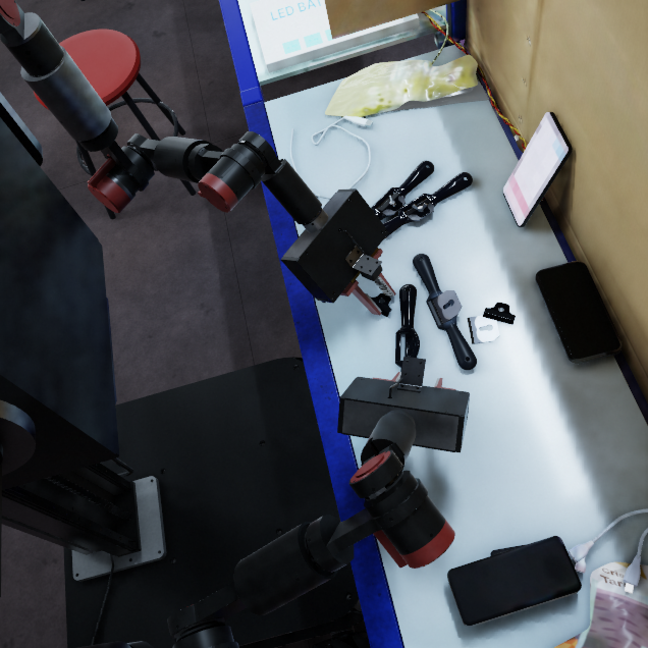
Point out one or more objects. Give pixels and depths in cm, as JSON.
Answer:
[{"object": "white charging cable", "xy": [358, 120], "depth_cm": 124.2}, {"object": "black box", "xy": [536, 563], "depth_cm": 83.2}, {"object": "yellow plastic bag", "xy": [373, 87], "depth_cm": 125.4}, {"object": "standing phone", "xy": [536, 165], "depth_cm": 102.4}, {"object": "black spokeshave", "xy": [407, 329], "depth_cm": 103.3}, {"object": "black phone", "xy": [576, 327], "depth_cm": 98.5}]

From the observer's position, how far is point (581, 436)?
36.46 inches

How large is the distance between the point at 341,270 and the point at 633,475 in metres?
0.465

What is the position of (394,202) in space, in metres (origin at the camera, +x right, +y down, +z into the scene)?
(0.114, -0.197, 1.132)

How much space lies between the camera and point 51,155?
2.425 m

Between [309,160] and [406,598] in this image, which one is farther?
[309,160]

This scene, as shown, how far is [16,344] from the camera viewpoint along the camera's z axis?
60.3cm

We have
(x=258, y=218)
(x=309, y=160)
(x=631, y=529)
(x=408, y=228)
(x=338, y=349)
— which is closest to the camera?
(x=631, y=529)

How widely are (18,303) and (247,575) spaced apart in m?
0.341

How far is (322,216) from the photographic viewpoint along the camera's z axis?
964 millimetres

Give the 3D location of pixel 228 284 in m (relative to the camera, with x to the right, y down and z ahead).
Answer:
(-0.277, -0.114, 2.042)

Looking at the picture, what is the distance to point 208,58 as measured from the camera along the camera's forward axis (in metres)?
2.515

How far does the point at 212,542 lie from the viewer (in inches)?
54.79

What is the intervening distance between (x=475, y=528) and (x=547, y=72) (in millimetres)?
624

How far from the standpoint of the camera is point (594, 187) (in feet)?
3.029

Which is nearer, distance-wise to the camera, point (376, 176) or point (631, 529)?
point (631, 529)

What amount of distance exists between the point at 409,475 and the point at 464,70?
2.807 ft

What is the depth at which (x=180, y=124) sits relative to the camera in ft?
7.819
